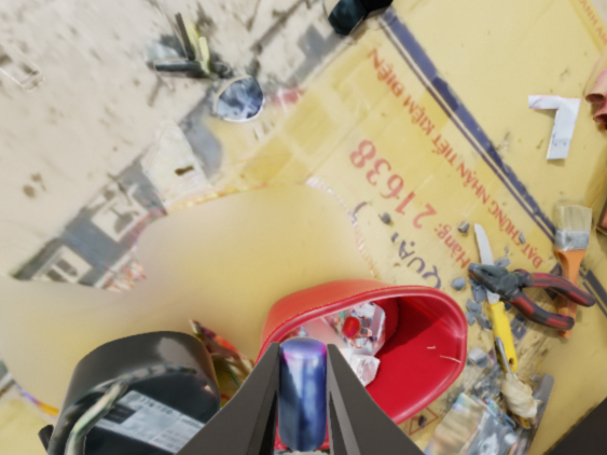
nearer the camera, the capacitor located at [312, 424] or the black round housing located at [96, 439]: capacitor
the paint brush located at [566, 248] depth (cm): 39
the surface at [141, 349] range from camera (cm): 20
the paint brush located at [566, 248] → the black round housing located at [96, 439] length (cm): 56
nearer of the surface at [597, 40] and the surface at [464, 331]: surface at [464, 331]
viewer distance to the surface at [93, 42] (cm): 24
